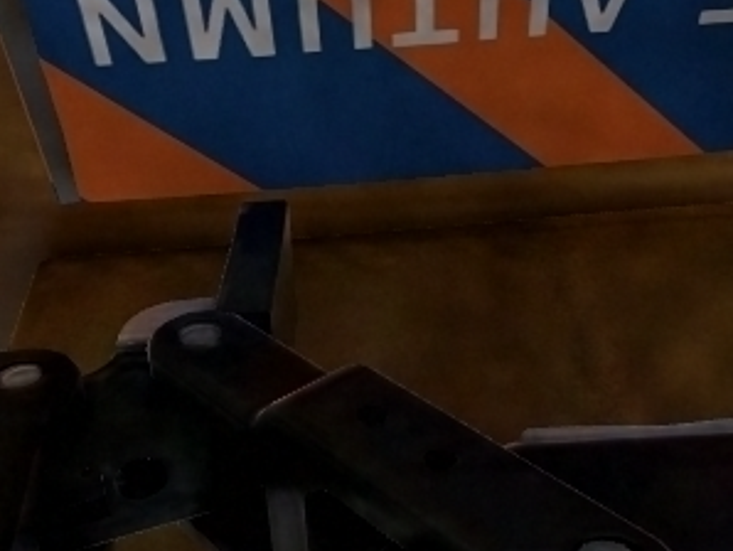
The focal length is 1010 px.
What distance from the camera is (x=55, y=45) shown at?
0.16 metres

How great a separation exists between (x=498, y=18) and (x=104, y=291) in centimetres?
11.3

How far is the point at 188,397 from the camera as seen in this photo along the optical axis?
109 millimetres

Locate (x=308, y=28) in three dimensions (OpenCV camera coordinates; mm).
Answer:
(-9, -39, 158)

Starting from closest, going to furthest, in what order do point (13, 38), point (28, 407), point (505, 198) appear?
point (28, 407) → point (13, 38) → point (505, 198)

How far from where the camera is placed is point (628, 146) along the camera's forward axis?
0.593 ft

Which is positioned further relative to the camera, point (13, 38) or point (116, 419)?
point (13, 38)

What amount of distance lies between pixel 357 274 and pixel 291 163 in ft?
0.18

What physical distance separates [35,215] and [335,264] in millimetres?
68

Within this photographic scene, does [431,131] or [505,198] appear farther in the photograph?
[505,198]

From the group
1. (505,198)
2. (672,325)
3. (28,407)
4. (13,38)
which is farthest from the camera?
(505,198)

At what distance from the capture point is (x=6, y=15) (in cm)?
15.4

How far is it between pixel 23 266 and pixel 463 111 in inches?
4.79

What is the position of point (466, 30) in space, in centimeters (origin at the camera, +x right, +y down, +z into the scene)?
(1.6, -4.0, 16.1)

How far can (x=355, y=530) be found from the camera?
0.341 ft

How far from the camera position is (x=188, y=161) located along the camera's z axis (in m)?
0.18

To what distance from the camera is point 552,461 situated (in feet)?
0.32

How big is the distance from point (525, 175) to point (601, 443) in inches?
5.49

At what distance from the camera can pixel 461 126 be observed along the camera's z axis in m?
0.17

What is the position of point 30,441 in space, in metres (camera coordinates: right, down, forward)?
(-0.032, 0.016, 0.101)

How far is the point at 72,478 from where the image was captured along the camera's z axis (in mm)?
113

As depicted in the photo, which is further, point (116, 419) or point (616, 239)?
point (616, 239)
